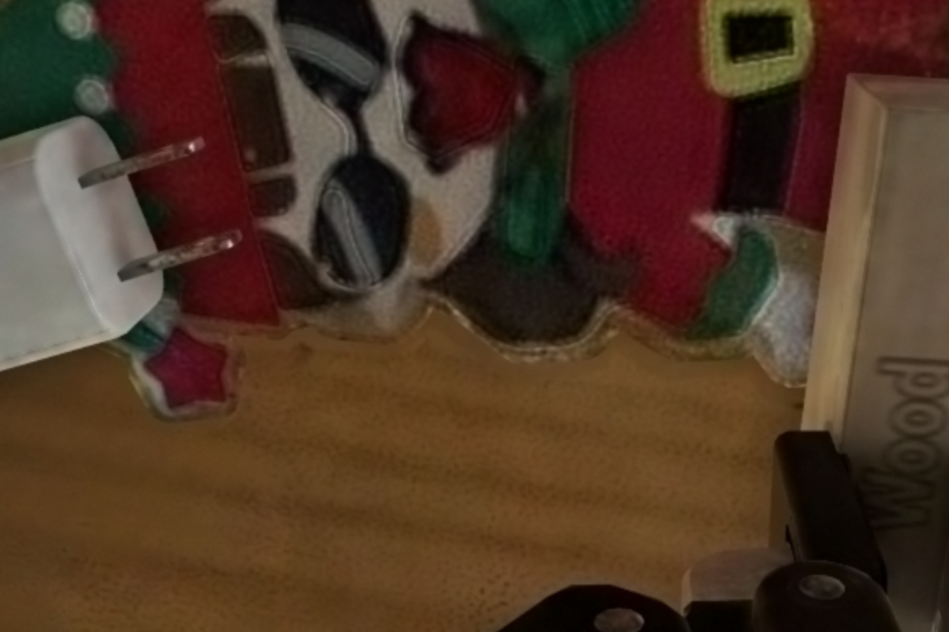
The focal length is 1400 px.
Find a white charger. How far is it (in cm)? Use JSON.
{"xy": [85, 253], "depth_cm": 17.3}
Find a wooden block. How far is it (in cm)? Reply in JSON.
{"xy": [887, 233], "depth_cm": 14.7}
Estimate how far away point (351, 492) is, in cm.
21.1
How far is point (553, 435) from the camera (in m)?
0.21
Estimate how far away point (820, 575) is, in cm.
12.3
